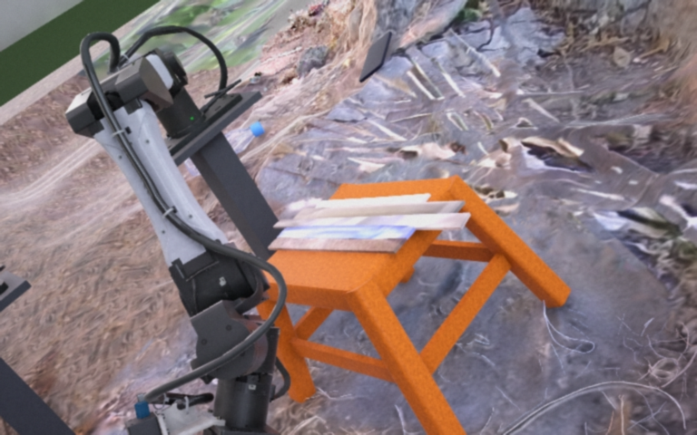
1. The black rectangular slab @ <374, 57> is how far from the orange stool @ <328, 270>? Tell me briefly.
Looks like 102.8cm.
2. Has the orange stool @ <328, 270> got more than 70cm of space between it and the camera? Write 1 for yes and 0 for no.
1
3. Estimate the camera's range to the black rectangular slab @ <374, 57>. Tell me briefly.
Close to 179.2cm.
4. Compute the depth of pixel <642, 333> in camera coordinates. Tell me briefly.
About 88.9cm.
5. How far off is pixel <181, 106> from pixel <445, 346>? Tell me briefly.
Best guess: 55.6cm.
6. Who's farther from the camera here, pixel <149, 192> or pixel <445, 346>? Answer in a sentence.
Pixel <445, 346> is further.
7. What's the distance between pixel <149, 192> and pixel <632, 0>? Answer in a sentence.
I get 118.0cm.
